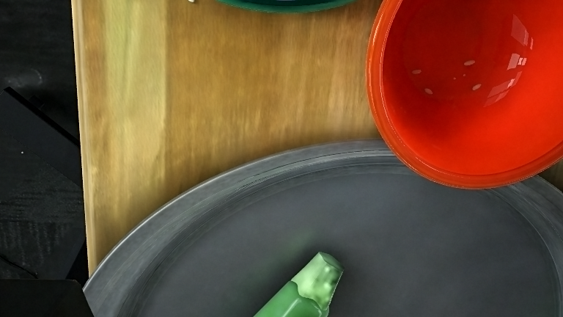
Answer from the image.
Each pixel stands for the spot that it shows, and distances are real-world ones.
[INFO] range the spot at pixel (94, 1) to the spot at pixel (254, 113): 88 mm
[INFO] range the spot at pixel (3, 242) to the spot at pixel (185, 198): 1032 mm
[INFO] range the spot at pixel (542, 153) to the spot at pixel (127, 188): 200 mm
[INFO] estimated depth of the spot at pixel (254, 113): 232 mm
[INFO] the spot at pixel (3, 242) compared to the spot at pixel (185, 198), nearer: the spot at pixel (185, 198)
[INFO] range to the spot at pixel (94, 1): 203 mm
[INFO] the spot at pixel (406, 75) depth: 229 mm
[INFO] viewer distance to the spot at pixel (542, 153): 203 mm
